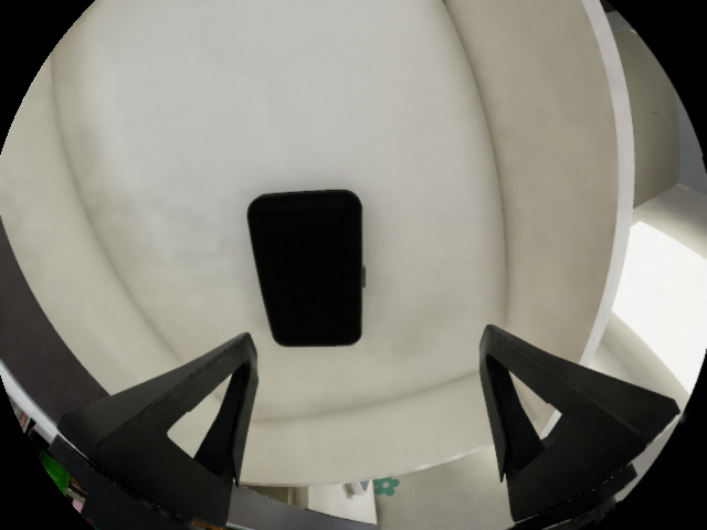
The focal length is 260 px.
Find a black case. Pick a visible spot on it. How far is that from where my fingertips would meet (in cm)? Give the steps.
Where the fingertips would meet: pixel (366, 347), depth ≈ 9.6 cm
Black case: pixel (286, 254), depth ≈ 13.9 cm
Forward = object depth - fingertip depth = 13.9 - 9.6 = 4.3 cm
Right of the fingertips ≈ -4.2 cm
Down from the fingertips ≈ -3.8 cm
Total distance = sqrt(forward^2 + right^2 + down^2) = sqrt(4.3^2 + (-4.2)^2 + (-3.8)^2) = 7.1 cm
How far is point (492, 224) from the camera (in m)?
0.160
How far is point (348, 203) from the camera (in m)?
0.129
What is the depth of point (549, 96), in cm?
6.9
